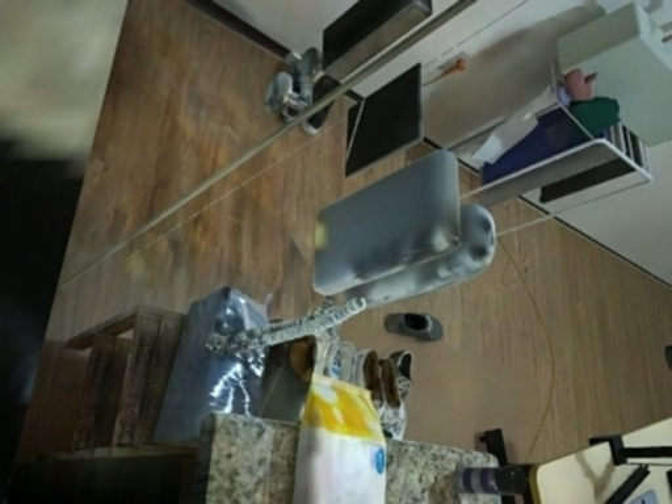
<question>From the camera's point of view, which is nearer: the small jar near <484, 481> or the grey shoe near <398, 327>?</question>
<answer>Going with the small jar.</answer>
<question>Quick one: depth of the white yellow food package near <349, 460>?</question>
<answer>About 0.81 m from the camera.</answer>
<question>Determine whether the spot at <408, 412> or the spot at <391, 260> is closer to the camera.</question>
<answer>It's the spot at <391, 260>.</answer>
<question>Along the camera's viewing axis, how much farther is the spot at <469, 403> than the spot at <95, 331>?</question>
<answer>Roughly 1.11 m.</answer>
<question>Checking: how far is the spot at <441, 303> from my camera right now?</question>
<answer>Roughly 2.49 m.</answer>
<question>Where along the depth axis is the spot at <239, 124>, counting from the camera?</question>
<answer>The depth is 2.04 m.</answer>
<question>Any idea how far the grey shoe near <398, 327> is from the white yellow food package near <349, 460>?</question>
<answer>Close to 1.40 m.</answer>
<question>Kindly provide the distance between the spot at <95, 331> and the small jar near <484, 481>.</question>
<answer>Estimated: 0.87 m.</answer>
